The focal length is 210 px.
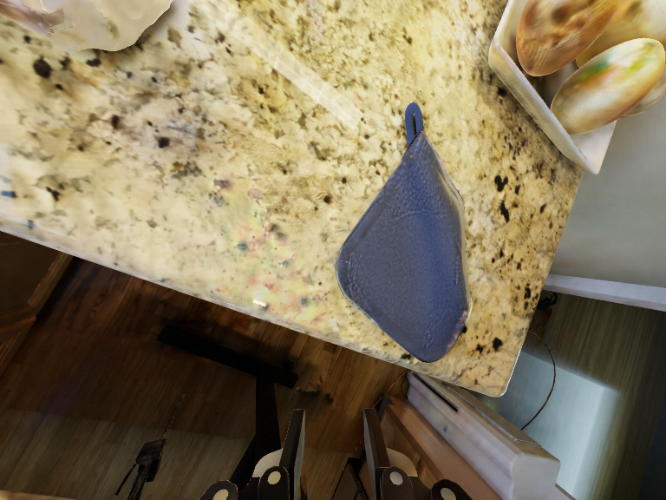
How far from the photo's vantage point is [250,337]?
1047mm

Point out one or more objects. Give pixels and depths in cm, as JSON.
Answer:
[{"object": "large onion", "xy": [620, 82], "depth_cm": 22.1}, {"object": "white dehumidifier", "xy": [532, 477], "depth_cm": 88.6}]

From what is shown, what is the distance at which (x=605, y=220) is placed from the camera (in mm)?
745

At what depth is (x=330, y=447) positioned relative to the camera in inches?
48.82

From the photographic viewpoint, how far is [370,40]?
204 mm

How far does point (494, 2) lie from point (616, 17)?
0.151m

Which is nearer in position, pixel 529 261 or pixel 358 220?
pixel 358 220

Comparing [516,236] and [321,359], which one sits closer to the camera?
[516,236]

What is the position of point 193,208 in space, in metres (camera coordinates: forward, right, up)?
(0.161, -0.108, 0.032)

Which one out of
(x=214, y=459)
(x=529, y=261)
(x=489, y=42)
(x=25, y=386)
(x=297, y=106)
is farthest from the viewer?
(x=214, y=459)

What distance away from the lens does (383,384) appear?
4.427 ft

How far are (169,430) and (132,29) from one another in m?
1.416

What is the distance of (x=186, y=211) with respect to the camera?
0.159m

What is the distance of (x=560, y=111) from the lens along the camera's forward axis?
0.268 meters

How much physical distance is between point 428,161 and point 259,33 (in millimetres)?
194

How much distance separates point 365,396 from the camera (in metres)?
1.305

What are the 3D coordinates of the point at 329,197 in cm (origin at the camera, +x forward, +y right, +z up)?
(19.8, -0.3, 5.0)

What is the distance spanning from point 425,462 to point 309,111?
1400 mm
